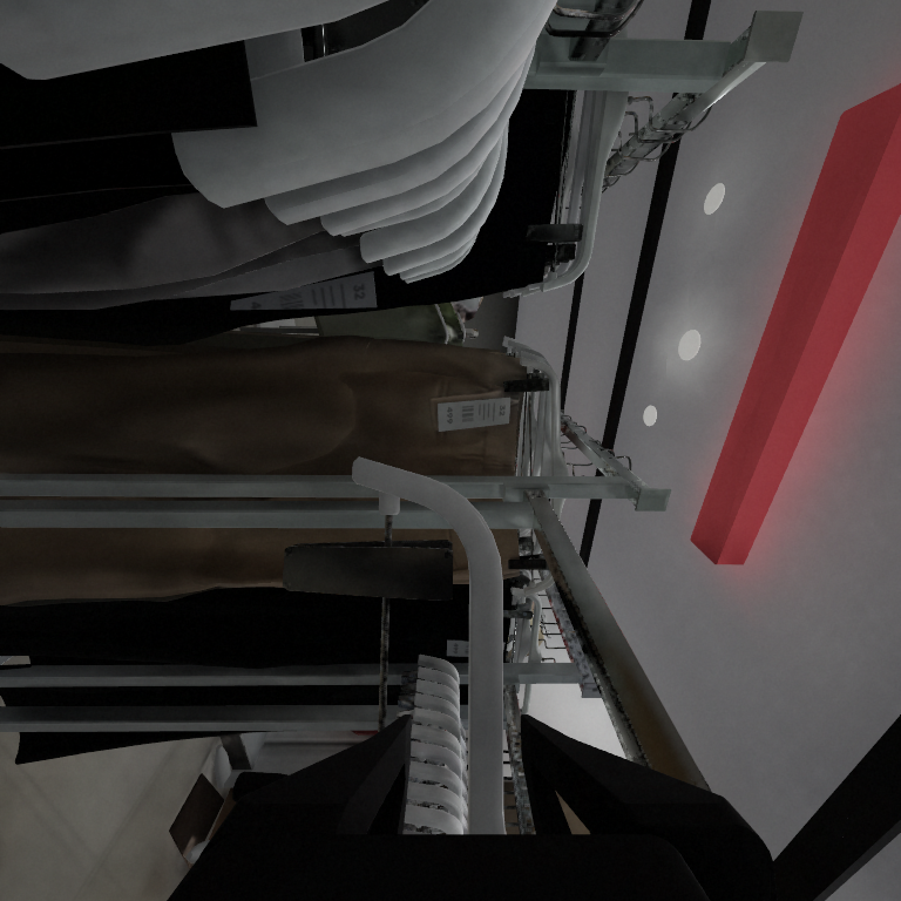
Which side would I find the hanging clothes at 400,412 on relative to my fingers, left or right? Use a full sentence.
In this image, the hanging clothes at 400,412 sits on the gripper's left.
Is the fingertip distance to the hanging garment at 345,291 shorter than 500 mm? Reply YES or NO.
YES
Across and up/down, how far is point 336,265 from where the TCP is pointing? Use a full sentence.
Depth aside, aligning with point 336,265 needs a move of 66 mm to the left and 204 mm up.
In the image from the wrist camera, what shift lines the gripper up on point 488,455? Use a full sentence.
You point straight at point 488,455 after moving 50 mm to the right and 142 mm up.
